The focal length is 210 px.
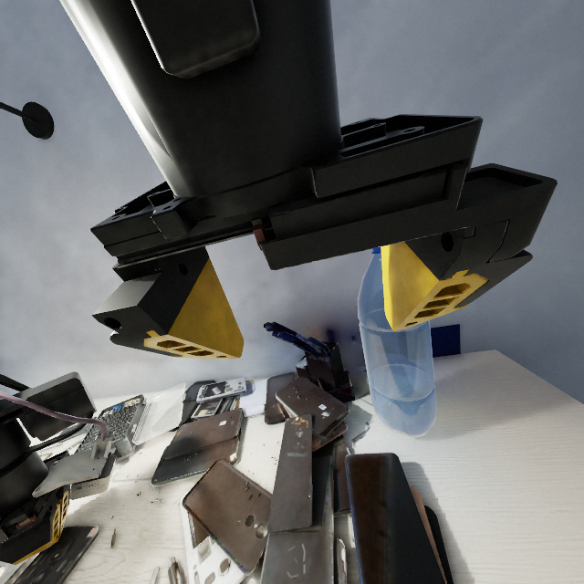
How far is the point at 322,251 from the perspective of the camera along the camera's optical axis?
0.055 meters

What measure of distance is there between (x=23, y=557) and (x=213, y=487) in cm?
23.6

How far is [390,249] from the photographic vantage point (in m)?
0.105

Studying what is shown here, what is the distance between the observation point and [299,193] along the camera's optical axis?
0.052 meters

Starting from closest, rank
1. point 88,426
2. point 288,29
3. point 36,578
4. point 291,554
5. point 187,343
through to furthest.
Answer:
point 288,29
point 187,343
point 291,554
point 36,578
point 88,426

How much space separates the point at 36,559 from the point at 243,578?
0.307 metres

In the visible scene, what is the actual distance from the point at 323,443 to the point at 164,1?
0.432 metres

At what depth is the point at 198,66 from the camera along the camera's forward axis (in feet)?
0.109

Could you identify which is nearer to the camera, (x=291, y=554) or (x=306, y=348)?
(x=291, y=554)

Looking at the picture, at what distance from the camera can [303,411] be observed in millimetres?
395

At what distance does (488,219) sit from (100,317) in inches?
4.85

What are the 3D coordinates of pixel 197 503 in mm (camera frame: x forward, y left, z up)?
(310, 140, -314)

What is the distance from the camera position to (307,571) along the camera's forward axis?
0.713 ft

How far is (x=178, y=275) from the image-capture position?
97mm

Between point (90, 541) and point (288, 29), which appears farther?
point (90, 541)

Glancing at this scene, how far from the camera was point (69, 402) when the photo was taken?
30.0cm

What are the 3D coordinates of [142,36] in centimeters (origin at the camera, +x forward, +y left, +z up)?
(3.5, 2.5, 4.3)
